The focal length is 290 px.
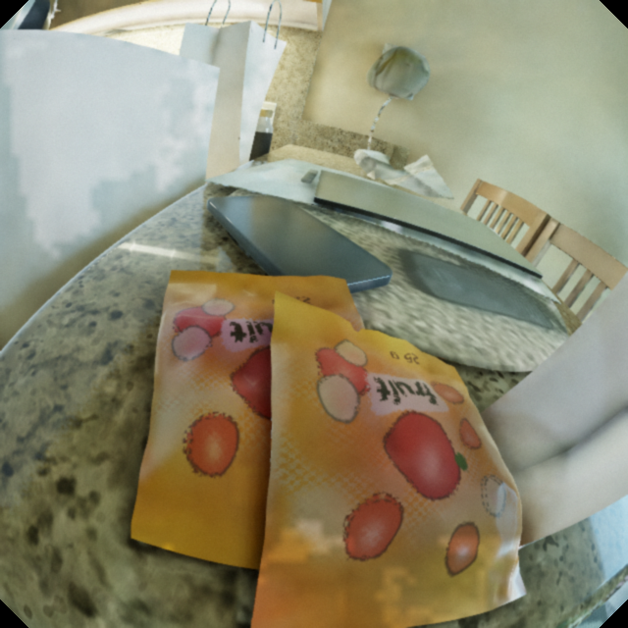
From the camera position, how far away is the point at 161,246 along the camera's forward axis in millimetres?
166

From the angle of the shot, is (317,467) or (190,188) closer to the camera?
(317,467)

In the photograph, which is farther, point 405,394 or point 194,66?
point 194,66

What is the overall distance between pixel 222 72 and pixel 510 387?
1.893ft

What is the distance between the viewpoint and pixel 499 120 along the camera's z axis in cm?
82.7

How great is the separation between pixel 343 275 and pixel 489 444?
11.1cm

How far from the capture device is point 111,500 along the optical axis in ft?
0.18

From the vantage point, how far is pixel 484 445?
7.3 centimetres

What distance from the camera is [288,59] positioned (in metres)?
0.75

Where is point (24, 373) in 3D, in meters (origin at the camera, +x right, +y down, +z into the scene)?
(-0.113, 0.023, 0.072)

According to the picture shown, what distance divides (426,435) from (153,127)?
0.29 metres

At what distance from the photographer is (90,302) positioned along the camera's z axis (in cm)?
11.2

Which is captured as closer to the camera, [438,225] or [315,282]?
[315,282]

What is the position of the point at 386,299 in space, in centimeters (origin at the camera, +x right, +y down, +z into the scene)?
(4.1, -0.8, 16.3)

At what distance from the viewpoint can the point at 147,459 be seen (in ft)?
0.20

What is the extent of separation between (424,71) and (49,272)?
3.789 feet

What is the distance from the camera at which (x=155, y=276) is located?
0.14 metres

